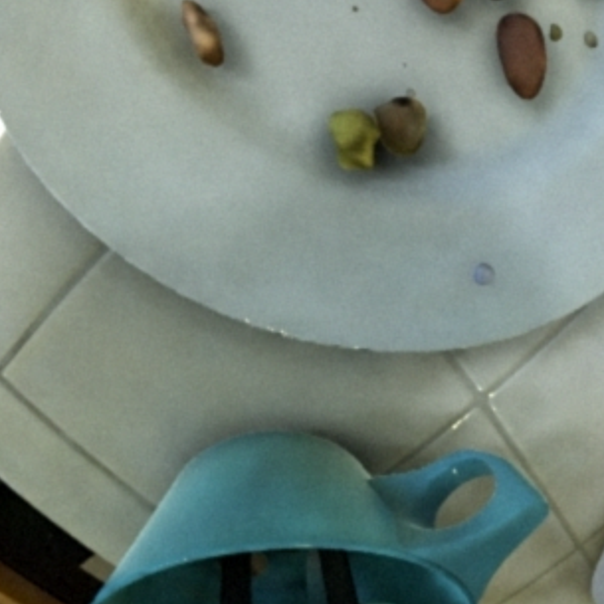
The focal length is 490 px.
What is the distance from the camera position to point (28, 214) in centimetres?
11.6

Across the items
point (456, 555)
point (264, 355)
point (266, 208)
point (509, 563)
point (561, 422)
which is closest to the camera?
point (456, 555)

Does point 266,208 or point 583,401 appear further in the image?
point 583,401

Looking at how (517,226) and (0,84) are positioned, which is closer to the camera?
(0,84)

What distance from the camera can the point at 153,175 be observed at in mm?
99

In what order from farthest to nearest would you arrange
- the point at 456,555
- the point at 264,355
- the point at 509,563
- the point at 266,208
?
the point at 509,563, the point at 264,355, the point at 266,208, the point at 456,555

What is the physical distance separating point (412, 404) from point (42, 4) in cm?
14.6

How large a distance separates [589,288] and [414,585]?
0.095 m

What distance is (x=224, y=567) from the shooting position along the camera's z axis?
10.3 centimetres

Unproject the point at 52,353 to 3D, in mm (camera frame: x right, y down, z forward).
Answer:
(-72, 15, 129)

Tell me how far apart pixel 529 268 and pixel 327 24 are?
2.99 inches

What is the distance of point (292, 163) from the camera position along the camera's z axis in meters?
0.107

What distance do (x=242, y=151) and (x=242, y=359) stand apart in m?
0.059

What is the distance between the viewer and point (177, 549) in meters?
0.081

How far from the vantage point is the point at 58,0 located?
8.5cm

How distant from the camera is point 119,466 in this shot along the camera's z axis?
0.468 feet

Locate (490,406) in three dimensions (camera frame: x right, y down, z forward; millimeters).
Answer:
(62, 33, 150)

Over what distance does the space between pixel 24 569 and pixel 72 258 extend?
0.399m

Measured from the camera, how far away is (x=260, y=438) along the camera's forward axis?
0.438 feet

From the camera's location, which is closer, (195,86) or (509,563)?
(195,86)

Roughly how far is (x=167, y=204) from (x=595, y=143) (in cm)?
11.0

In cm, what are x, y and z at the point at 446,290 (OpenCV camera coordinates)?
(3.4, -0.3, 11.3)

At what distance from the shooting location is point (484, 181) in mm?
115
